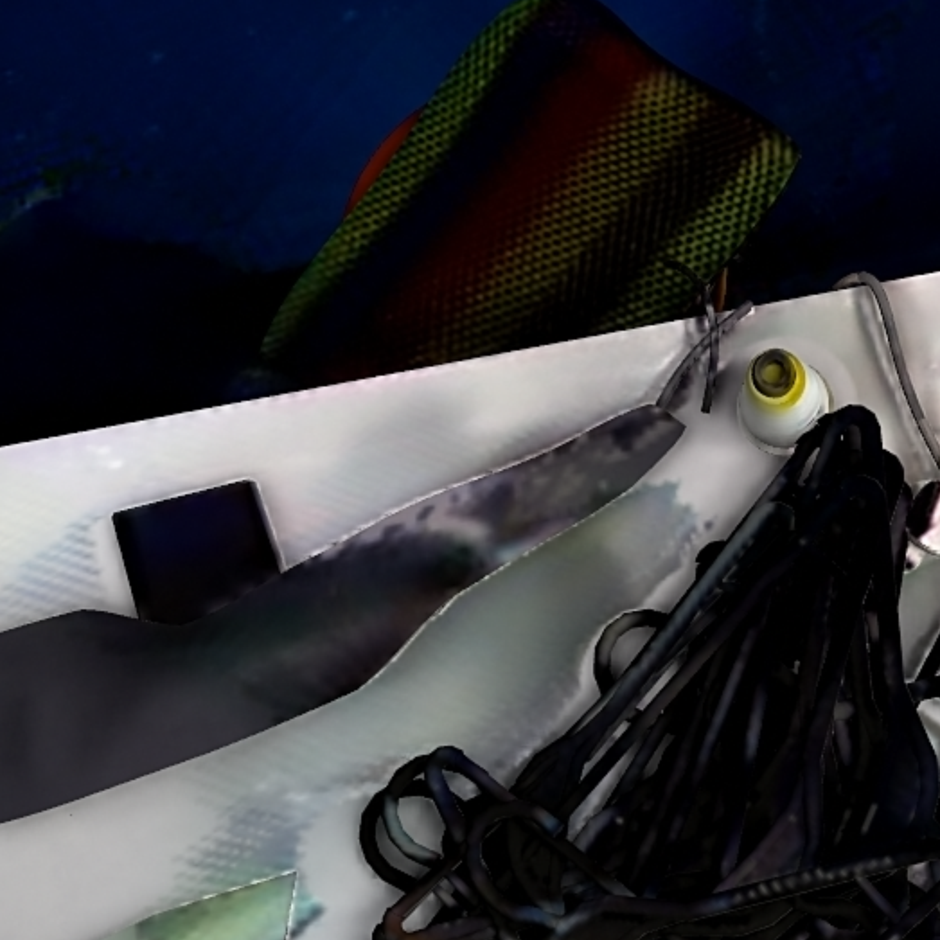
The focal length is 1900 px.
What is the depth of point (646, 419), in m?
1.227
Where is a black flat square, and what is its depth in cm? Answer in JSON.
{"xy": [238, 550], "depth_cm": 124.5}
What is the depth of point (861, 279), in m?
1.228
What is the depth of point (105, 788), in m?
1.231
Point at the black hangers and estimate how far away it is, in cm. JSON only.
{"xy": [888, 809], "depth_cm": 113.8}
